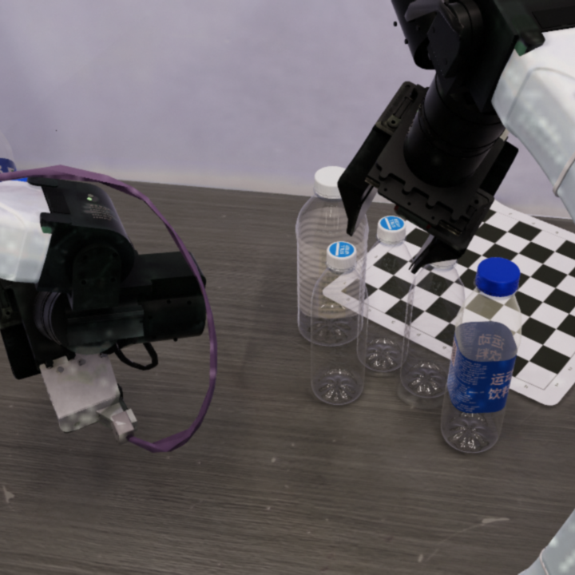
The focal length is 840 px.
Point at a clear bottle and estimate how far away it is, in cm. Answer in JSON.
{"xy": [334, 377], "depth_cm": 92.3}
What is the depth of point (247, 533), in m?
0.830
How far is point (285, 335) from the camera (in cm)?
105.0
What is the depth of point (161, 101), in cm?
126.6
